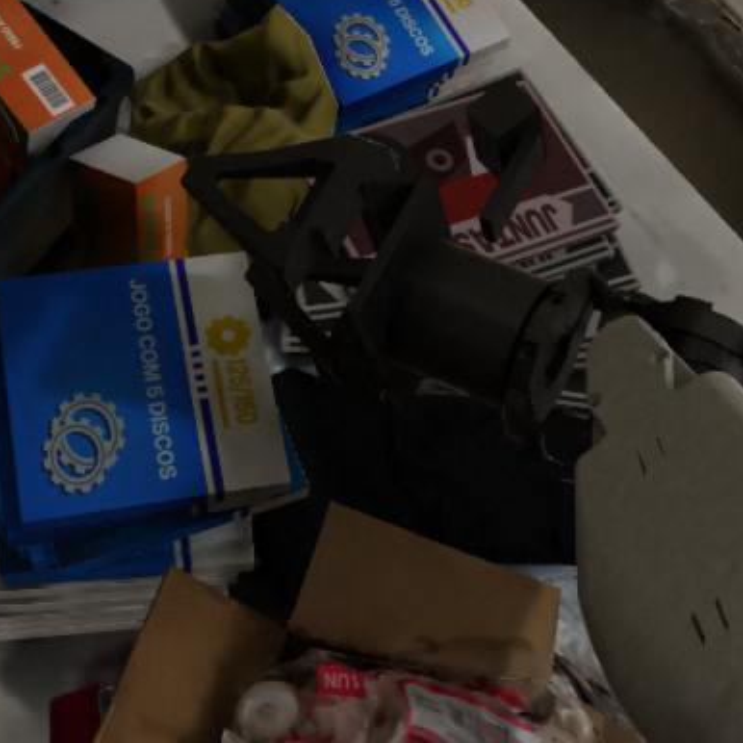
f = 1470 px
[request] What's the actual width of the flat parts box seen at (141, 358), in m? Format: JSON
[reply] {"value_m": 0.123}
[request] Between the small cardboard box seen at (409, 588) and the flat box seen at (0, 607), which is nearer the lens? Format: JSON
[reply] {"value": "small cardboard box"}
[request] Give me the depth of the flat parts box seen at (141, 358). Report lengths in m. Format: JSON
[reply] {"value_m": 0.708}
